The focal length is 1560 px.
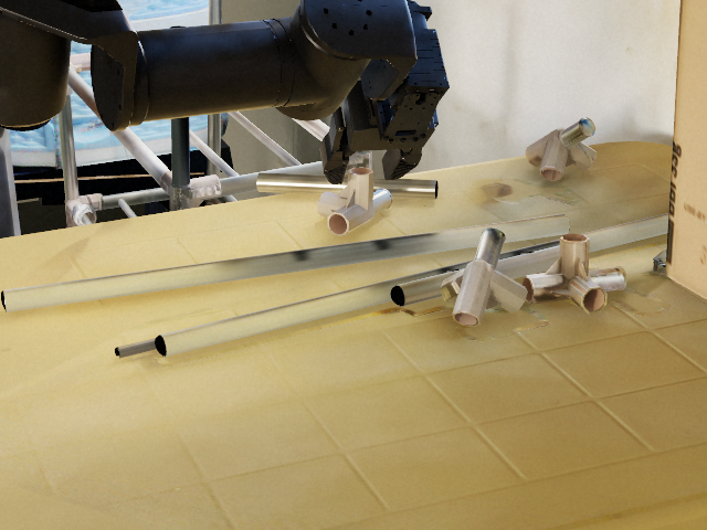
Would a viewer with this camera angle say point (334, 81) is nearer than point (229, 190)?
Yes

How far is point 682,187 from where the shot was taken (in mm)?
1428

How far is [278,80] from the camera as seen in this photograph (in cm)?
131.4

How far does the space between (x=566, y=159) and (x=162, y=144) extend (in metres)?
1.04

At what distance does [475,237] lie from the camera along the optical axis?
1.56m

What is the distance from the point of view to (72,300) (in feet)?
4.79

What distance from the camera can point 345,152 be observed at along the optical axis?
1.54 metres

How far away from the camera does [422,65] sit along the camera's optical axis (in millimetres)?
1375

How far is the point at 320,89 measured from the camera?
52.71 inches

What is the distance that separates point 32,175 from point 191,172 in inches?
10.64

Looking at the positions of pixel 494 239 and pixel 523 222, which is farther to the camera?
pixel 523 222

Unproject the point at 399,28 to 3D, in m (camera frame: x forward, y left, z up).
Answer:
(1.316, -0.039, 0.200)

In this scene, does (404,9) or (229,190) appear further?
(229,190)

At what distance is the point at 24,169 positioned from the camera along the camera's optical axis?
2548 mm

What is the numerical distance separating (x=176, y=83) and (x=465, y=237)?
401 millimetres

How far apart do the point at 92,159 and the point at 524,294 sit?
1.33 metres

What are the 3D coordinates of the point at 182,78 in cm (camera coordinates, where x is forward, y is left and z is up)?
(127.4, 13.9, 15.2)

